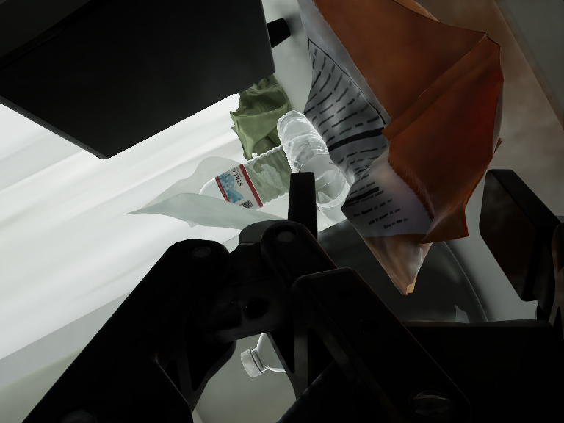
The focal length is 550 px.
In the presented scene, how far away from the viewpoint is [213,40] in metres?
0.394

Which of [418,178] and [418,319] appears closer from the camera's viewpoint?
[418,178]

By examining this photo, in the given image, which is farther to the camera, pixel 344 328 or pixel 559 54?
pixel 559 54

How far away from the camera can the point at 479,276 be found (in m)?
0.301

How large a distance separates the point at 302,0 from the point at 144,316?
118 mm

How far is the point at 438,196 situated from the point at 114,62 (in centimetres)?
28.5

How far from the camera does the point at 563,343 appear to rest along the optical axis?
0.092m

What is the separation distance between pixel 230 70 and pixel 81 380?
399 mm

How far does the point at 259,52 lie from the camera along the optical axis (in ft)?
1.477

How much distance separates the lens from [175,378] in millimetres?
103

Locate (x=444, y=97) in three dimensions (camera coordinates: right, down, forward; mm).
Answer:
(43, -30, 146)

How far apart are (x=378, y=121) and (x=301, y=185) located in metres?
0.042

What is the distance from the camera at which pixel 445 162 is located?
0.446 ft

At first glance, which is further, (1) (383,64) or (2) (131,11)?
(2) (131,11)

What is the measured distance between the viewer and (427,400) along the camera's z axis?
2.82 inches

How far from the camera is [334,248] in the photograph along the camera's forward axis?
343 mm

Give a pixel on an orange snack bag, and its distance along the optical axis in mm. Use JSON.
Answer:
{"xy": [418, 93], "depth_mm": 156}

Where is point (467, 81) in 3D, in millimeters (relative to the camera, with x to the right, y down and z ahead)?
(48, -34, 142)
